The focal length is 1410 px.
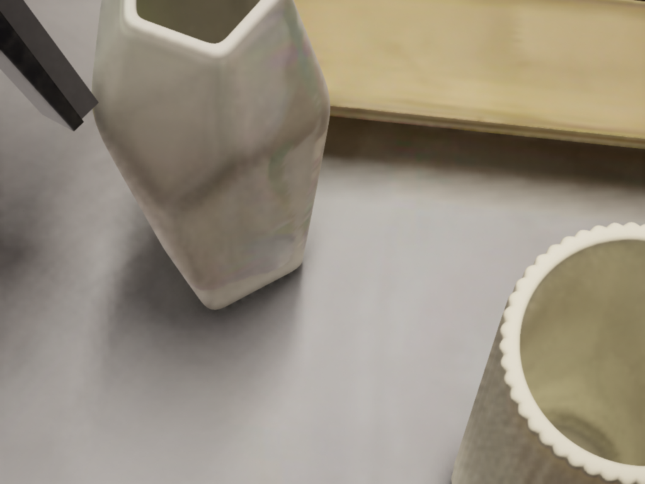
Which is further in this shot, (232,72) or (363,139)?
(363,139)

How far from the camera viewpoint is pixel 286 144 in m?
0.459

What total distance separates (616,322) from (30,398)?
0.256 metres

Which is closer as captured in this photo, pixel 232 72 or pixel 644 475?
pixel 644 475

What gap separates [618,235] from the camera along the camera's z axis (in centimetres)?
39.9

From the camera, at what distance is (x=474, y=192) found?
2.048 ft

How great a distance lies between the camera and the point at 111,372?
59.5 centimetres

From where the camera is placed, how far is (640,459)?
54.0 cm

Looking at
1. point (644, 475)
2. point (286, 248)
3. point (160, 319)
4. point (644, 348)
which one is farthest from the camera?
point (160, 319)

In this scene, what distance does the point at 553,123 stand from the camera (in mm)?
575

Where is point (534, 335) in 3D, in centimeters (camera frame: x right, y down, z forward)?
(6.9, 3.1, 46.2)

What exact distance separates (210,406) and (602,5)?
0.774 feet

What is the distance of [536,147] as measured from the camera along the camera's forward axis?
2.074ft

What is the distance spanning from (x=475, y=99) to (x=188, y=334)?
15.7 cm

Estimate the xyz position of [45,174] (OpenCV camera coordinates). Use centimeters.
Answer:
(-12.4, -3.0, 62.8)

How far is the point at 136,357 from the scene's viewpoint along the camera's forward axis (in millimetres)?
597

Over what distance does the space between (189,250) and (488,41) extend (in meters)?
0.166

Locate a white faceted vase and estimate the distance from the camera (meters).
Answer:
(247,81), 0.420 meters
